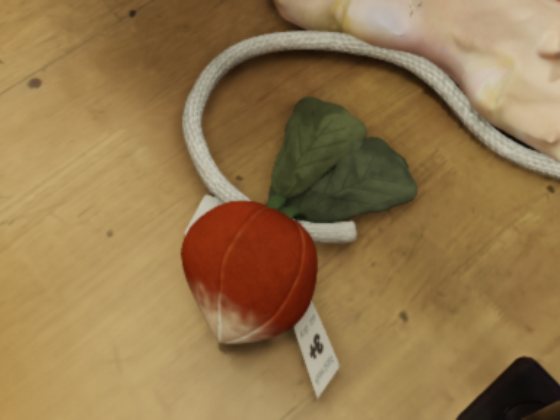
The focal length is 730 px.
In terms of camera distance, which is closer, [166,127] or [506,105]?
[506,105]

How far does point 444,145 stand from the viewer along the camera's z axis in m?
0.51

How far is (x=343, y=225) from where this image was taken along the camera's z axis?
1.539ft

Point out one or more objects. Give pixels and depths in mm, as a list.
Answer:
- radish plush (253, 255): 400 mm
- white rope (436, 83): 509 mm

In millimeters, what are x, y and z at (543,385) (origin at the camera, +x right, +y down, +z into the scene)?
(157, 105, 432)

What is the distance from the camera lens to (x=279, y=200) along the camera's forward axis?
457 millimetres

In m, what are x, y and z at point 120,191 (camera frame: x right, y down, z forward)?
(-0.107, -0.012, 0.498)

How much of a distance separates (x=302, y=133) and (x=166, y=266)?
0.424 ft

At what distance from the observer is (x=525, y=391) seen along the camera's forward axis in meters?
0.43

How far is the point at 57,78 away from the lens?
537 mm

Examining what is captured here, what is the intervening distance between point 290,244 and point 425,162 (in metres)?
0.14

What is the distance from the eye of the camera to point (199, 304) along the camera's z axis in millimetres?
428

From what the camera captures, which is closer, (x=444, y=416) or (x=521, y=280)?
(x=444, y=416)

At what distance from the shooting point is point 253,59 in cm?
54.1

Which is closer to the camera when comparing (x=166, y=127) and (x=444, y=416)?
(x=444, y=416)

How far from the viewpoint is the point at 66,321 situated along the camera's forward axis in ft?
1.52

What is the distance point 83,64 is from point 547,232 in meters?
0.35

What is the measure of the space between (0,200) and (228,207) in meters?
0.17
